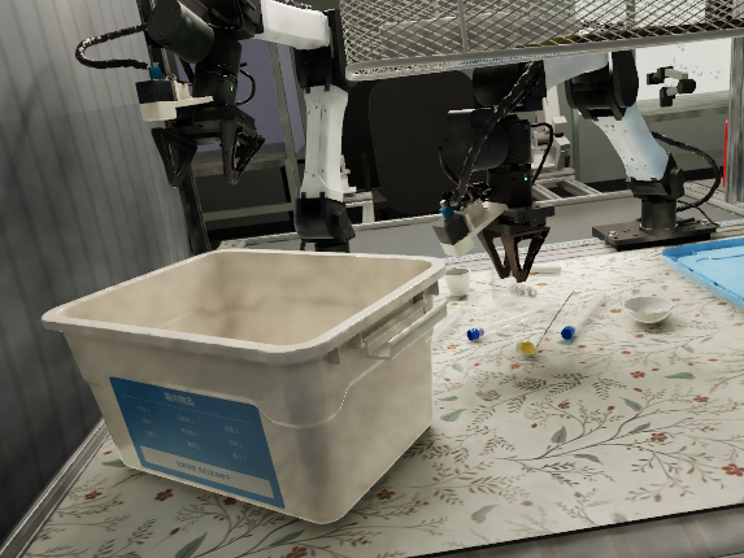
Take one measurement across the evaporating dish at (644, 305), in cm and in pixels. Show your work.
True span ≈ 6.1 cm
Edges: (624, 309), (672, 309)
Apparent span = 672 - 624 = 48 px
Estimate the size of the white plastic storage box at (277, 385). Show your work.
True span ≈ 32.8 cm
Edges: (83, 378), (432, 392)
Apparent span = sqrt((432 - 83)^2 + (392 - 378)^2) = 349 px
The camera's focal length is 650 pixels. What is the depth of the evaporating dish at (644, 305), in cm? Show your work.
Distance from the camera = focal length * true span / apparent span = 650 * 6.1 / 48 = 82.6 cm
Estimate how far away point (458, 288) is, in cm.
104.2
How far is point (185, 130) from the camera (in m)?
0.899
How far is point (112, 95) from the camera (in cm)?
103.0
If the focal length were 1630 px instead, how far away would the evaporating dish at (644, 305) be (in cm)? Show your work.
Distance from the camera = focal length * true span / apparent span = 1630 * 6.1 / 48 = 207.1 cm
